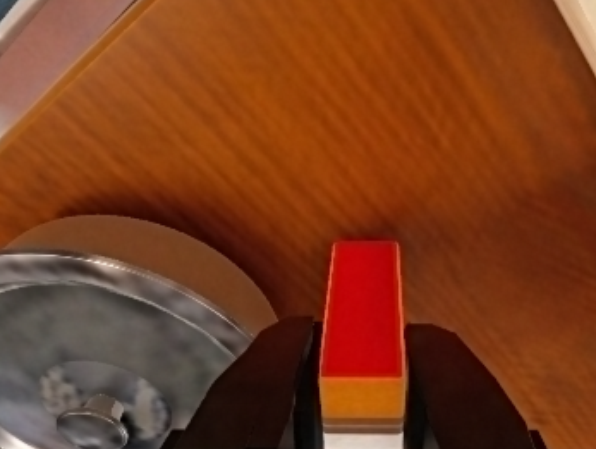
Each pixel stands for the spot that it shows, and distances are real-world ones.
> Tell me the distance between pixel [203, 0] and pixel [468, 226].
8.0 centimeters
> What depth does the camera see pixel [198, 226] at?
14.5 centimeters
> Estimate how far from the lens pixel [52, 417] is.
15.1 centimeters
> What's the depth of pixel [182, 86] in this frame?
12.5 centimeters
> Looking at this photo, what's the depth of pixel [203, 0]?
11.4 centimeters
